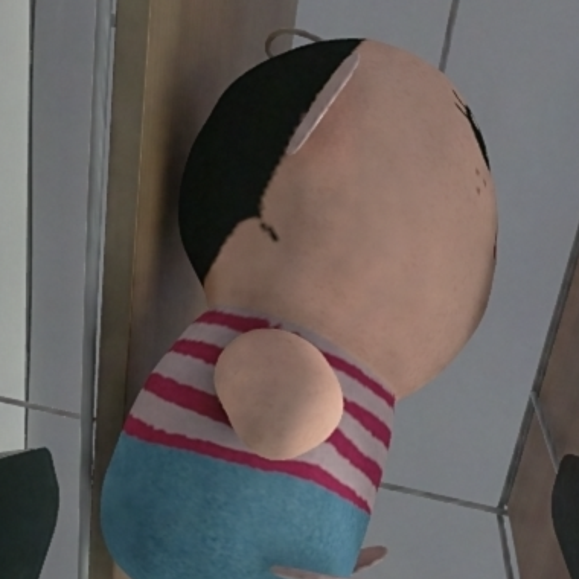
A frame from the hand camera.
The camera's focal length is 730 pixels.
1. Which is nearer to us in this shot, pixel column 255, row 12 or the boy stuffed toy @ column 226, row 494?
The boy stuffed toy @ column 226, row 494.
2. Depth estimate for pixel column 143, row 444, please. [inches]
~7.2 inches.
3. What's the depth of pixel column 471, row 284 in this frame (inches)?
~7.8 inches.
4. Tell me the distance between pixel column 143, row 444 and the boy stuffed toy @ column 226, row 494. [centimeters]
~2.7 centimeters.
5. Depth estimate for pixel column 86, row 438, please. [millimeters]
~214 millimeters.
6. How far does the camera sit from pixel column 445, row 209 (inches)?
~7.1 inches.
